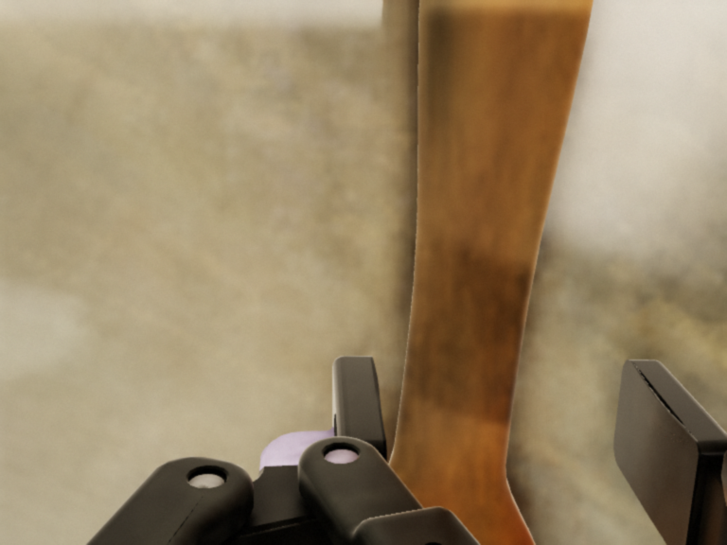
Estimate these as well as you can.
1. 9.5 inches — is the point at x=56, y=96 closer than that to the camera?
yes
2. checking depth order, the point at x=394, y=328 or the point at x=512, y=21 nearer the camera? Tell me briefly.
the point at x=512, y=21
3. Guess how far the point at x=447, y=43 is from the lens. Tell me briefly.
Looks like 5 inches.
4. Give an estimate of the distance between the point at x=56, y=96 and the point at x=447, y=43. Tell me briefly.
It comes to 3 inches.
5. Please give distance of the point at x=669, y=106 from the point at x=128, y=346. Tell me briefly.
I'd say 5 inches.
